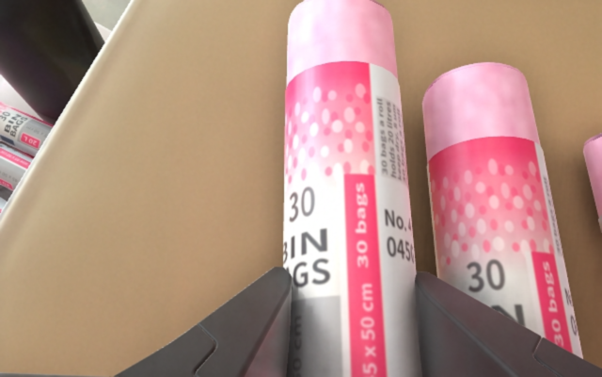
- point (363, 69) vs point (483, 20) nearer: Point (363, 69)
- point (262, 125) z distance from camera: 14.8 centimeters
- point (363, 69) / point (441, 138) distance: 2.8 centimeters
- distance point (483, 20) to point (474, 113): 5.7 centimeters
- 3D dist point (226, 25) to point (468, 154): 8.9 centimeters
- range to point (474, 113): 11.9 centimeters
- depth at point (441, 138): 12.4 centimeters
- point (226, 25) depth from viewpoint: 16.2 centimeters
